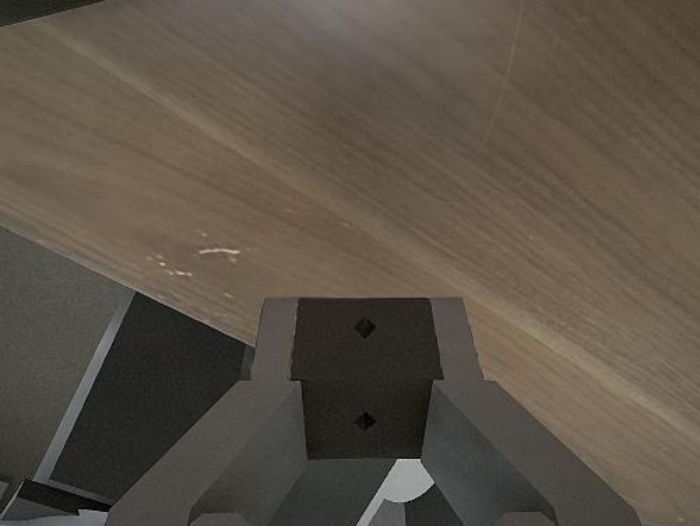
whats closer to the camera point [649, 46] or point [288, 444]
point [288, 444]
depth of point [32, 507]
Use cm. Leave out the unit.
42.4
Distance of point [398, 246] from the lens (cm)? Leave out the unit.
28.1
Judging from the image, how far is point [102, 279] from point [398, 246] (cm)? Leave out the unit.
134.6
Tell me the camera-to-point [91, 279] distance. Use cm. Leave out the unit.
144.0
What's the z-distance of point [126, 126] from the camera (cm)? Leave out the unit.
24.0
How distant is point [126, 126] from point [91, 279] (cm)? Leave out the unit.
134.1
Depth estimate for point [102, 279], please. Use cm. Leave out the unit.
143.9
